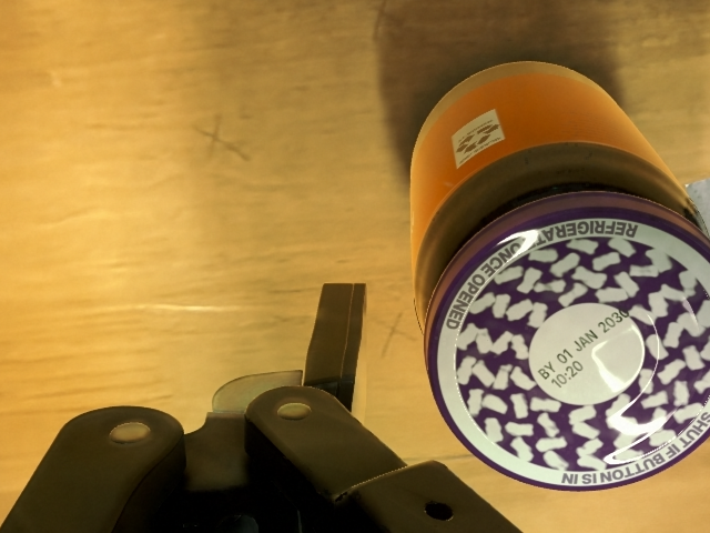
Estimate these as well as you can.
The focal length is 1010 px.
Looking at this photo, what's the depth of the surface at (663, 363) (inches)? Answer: 8 inches
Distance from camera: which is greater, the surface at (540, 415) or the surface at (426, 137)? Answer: The surface at (426, 137)
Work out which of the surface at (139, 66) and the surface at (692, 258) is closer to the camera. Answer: The surface at (692, 258)
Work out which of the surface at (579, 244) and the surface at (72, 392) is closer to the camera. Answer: The surface at (579, 244)
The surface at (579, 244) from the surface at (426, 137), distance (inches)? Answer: 4 inches
